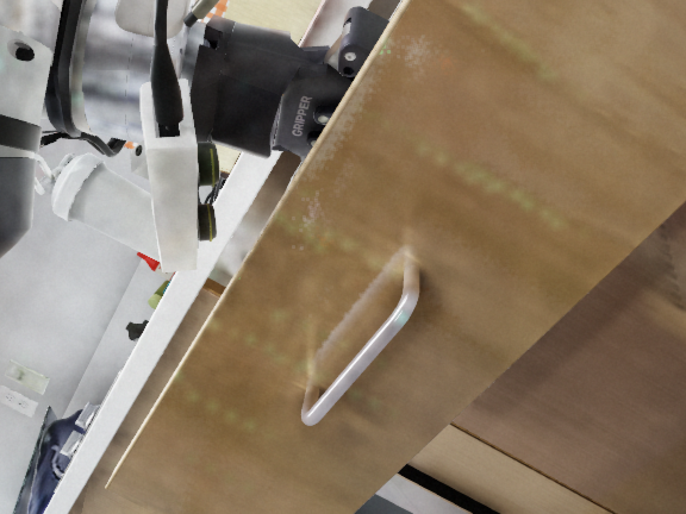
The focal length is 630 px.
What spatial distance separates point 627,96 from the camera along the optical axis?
26.6 cm

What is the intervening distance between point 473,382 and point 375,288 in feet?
0.265

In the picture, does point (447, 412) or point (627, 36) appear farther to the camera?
point (447, 412)

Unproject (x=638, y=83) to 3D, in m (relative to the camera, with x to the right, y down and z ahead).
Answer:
(0.120, -0.070, 0.263)

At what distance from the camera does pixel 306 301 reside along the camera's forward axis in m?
0.338

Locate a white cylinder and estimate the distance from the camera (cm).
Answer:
(120, 221), 83.6 cm

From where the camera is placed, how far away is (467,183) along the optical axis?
0.962 ft

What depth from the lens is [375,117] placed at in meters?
0.281

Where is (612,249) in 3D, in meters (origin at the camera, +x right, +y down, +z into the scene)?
(0.126, -0.004, 0.303)

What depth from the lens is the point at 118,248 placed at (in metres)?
1.395

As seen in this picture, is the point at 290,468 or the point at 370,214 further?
the point at 290,468

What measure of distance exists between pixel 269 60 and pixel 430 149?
0.108m

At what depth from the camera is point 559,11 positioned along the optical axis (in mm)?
252

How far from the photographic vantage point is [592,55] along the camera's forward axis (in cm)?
25.9

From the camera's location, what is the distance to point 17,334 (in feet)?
5.153

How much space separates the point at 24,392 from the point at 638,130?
69.98 inches

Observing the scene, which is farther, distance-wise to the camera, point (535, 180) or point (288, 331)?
point (288, 331)

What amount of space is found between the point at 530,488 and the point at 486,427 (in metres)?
0.111
